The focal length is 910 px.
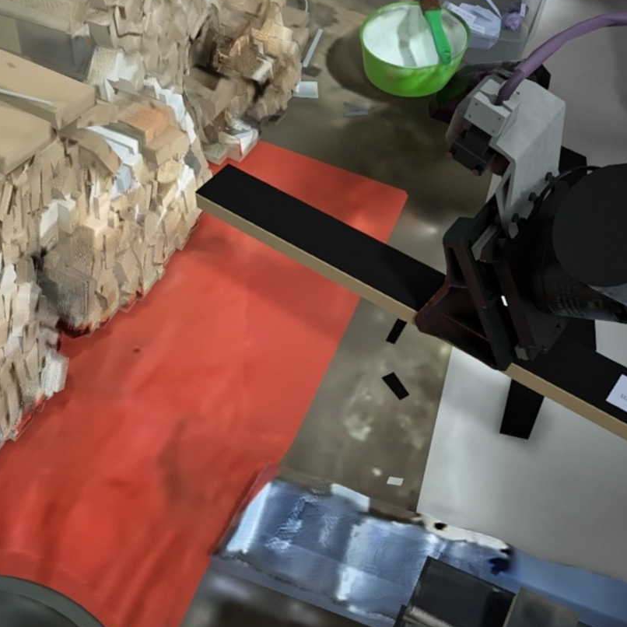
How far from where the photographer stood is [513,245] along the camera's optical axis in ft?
1.62

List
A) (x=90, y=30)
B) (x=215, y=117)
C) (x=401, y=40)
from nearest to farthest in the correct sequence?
(x=90, y=30) < (x=215, y=117) < (x=401, y=40)

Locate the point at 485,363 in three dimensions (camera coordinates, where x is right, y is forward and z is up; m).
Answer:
(0.105, 0.557, -0.031)

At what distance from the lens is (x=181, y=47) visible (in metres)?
0.99

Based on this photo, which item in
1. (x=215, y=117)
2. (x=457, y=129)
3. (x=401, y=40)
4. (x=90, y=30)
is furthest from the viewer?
(x=401, y=40)

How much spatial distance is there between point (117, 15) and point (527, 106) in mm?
541

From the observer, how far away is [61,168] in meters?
0.85

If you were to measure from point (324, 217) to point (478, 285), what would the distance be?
18.0 centimetres

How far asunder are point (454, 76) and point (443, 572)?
0.77 meters

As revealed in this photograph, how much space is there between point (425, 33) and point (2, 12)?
593 millimetres

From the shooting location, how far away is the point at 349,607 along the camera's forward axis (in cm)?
79.2

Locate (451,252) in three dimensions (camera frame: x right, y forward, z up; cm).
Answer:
(7.7, 50.8, 3.4)

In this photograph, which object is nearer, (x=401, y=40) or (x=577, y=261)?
(x=577, y=261)

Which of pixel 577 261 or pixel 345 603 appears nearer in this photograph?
pixel 577 261

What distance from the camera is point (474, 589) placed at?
59.9 centimetres

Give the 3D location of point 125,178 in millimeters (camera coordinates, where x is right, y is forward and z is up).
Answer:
(-190, 920, 136)

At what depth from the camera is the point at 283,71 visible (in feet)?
3.83

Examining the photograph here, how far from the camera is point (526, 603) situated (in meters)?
0.57

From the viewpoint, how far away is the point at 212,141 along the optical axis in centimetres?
112.9

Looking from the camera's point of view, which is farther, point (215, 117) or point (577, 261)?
point (215, 117)

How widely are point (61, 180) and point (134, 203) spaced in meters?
0.10

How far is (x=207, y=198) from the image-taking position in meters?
0.67

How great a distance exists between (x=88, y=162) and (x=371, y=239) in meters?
0.35
